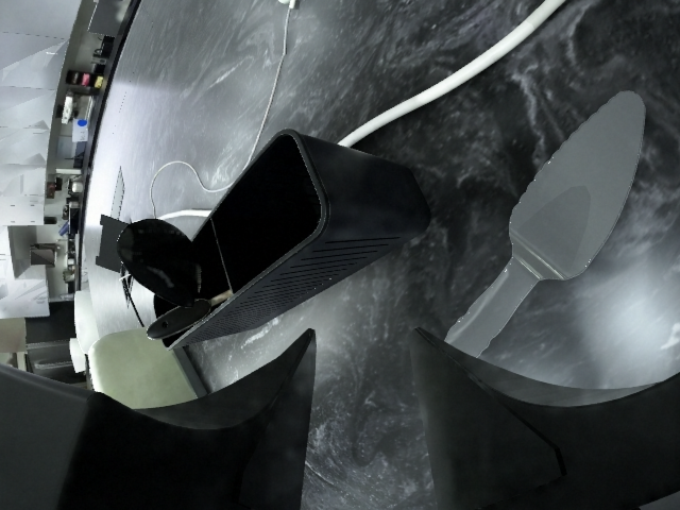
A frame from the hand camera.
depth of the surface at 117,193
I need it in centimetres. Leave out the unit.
89.2
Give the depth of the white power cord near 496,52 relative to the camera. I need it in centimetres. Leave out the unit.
16.7
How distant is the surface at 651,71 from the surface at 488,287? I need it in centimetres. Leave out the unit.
18.1
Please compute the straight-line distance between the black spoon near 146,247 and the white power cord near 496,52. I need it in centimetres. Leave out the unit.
23.1
